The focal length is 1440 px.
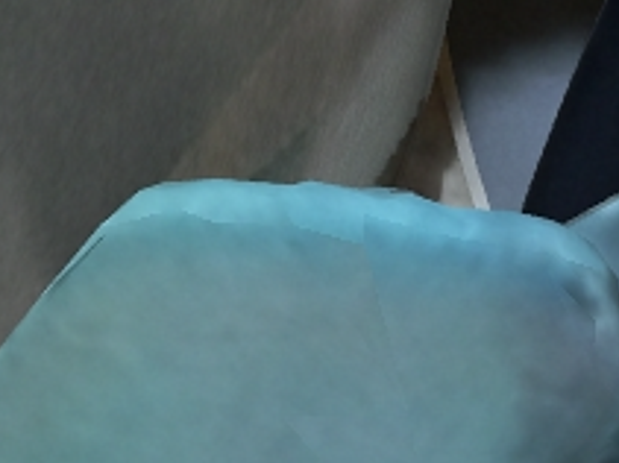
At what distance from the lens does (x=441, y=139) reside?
476 mm

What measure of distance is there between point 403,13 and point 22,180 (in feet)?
0.378

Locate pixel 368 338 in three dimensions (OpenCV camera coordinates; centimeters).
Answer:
(0.4, 0.6, 8.7)

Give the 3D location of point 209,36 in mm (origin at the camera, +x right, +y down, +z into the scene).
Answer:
(-13, -26, 193)

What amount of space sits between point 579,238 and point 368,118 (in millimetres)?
176

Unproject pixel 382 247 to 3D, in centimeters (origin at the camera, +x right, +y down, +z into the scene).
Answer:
(0.4, 0.1, 8.8)

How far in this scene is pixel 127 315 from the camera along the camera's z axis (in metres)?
0.083

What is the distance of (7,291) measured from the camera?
174mm

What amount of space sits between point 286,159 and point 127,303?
0.149 metres

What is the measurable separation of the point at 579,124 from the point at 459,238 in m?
0.238

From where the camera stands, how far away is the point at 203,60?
0.194 metres

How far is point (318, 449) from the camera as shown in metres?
0.086

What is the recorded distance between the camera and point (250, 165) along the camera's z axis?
0.718ft

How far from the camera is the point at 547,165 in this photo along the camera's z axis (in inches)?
12.75

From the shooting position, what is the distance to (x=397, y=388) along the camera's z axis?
0.087 metres

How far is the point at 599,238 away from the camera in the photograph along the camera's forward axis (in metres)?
0.094
